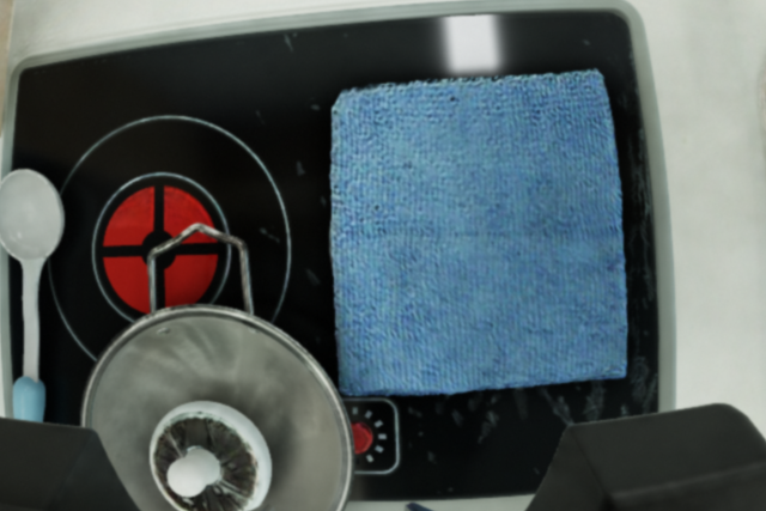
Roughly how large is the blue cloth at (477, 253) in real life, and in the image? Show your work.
Physical span ≈ 10.8 cm
Opposite edges: (466, 79), (486, 388)
Span in the image = √((486 − 466)² + (388 − 79)²) = 310 px
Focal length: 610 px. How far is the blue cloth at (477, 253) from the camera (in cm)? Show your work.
Distance = focal length × physical span / span in the image = 610 × 10.8 / 310 = 21.3 cm
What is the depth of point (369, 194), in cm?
21.0
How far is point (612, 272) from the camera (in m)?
0.195
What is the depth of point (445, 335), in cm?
20.1
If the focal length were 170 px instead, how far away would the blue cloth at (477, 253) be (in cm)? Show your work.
Distance = focal length × physical span / span in the image = 170 × 10.8 / 310 = 5.9 cm
